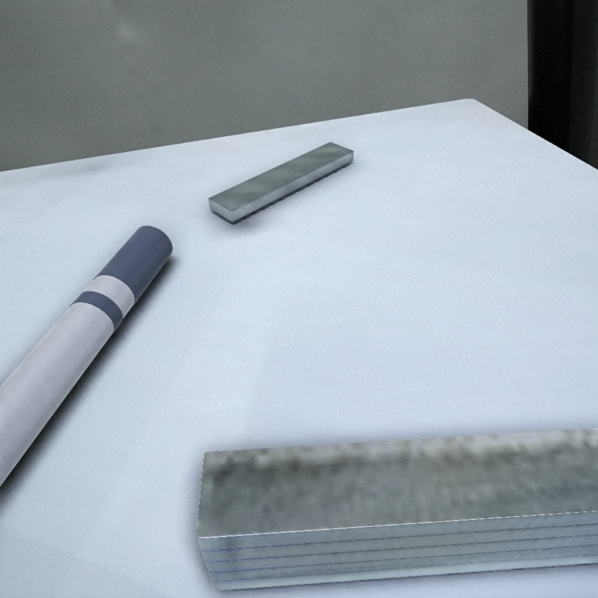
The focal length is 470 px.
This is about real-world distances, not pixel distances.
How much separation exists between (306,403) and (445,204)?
0.074 metres

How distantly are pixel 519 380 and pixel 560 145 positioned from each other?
0.151 meters

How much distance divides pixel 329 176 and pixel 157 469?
98mm

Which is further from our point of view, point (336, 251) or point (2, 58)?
point (2, 58)

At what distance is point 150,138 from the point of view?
3.503 feet

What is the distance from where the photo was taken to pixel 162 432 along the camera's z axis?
7.7cm

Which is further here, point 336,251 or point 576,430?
point 336,251

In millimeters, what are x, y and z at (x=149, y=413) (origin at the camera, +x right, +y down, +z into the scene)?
(-25, 19, 80)

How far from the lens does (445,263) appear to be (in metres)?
0.109

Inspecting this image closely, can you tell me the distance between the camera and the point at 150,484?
0.070m

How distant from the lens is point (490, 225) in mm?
119

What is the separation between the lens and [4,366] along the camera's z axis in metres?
0.088

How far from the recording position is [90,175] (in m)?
0.144

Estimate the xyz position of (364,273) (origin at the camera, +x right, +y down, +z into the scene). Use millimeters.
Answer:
(15, -6, 106)

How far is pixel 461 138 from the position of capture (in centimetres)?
15.8

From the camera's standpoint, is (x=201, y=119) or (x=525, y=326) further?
(x=201, y=119)

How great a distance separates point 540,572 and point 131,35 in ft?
3.567
